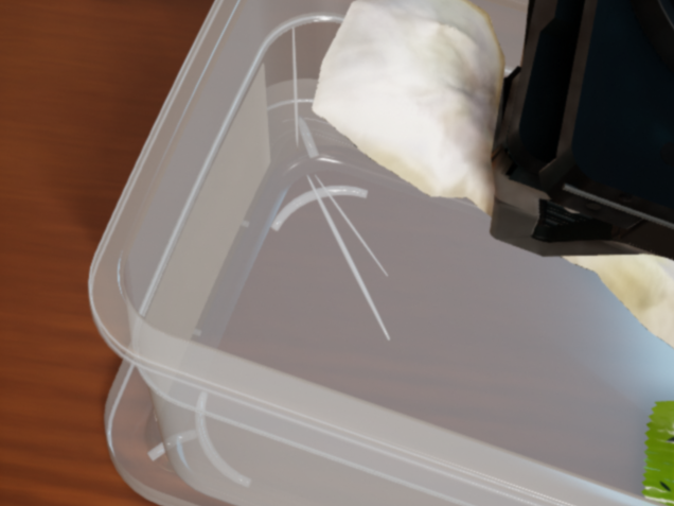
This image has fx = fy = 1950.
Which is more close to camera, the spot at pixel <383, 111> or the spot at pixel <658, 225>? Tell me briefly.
The spot at pixel <658, 225>, it seems.
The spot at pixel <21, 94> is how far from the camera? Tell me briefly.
Roughly 594 mm.
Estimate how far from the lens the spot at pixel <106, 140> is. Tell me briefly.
The spot at pixel <106, 140> sits about 588 mm away.
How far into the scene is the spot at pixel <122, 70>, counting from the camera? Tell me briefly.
Somewhere near 600 mm.
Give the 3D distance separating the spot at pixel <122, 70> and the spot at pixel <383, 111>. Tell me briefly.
Roughly 198 mm.
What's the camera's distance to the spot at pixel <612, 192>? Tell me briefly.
It's about 331 mm away.
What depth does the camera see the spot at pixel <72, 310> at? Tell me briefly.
560 mm.
